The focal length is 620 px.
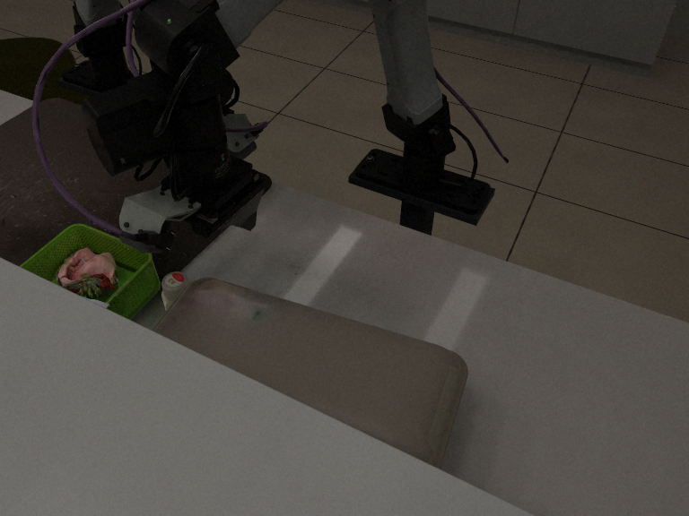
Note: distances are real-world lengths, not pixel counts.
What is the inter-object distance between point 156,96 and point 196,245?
0.315m

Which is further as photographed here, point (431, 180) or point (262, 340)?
point (431, 180)

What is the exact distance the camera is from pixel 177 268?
2.695 ft

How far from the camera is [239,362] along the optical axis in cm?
59.7

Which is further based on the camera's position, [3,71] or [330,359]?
[3,71]

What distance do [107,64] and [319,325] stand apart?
0.739 m

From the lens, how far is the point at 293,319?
0.635 metres

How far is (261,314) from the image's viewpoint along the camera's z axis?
0.639 meters

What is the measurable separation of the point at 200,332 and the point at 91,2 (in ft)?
2.117

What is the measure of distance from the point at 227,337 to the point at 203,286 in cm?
7.9

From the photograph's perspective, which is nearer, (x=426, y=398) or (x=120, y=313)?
(x=426, y=398)

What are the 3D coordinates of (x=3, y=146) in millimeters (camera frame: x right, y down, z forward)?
(-558, -182, 1016)

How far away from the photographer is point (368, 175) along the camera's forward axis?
95.0 centimetres

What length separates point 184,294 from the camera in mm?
670

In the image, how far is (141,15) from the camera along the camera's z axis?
565 millimetres

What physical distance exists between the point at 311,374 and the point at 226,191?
0.720 ft

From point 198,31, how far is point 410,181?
17.70 inches

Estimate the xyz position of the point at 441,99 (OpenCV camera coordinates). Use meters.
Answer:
(0.127, -0.207, 0.815)

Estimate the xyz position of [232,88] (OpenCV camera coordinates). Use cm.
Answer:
(-13.6, -20.7, 75.7)

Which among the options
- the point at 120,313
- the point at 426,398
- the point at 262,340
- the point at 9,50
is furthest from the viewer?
the point at 9,50

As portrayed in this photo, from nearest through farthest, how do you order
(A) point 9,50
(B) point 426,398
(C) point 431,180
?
(B) point 426,398 → (C) point 431,180 → (A) point 9,50

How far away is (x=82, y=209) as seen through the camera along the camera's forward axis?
58.6cm

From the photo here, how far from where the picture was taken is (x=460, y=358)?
2.081 feet
